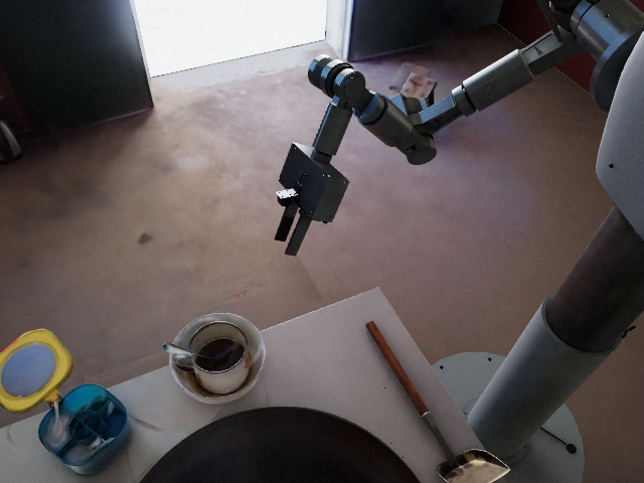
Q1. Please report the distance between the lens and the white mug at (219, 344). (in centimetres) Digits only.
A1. 106.4

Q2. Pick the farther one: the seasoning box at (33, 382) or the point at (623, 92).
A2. seasoning box at (33, 382)

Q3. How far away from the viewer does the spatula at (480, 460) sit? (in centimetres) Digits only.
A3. 97.7

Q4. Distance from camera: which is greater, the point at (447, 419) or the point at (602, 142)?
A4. point at (447, 419)

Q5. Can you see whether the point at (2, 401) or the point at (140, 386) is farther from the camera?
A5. point at (140, 386)

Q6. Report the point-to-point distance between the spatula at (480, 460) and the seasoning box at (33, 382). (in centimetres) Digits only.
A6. 79.6

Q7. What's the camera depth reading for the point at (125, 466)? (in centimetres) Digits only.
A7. 95.6

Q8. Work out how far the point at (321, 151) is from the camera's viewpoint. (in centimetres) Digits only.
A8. 96.1

